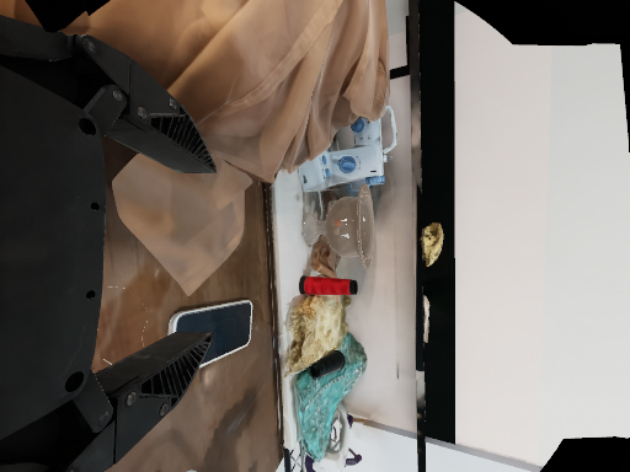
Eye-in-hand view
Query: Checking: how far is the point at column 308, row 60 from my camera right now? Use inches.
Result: 10.7 inches.
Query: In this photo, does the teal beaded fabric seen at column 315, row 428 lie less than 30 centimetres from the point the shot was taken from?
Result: No.
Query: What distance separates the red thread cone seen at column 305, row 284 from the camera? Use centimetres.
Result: 54.2 centimetres.
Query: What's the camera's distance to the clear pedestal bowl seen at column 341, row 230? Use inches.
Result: 19.6 inches.
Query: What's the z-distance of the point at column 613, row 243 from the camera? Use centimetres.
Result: 56.0 centimetres.
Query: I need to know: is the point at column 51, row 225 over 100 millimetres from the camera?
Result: No.
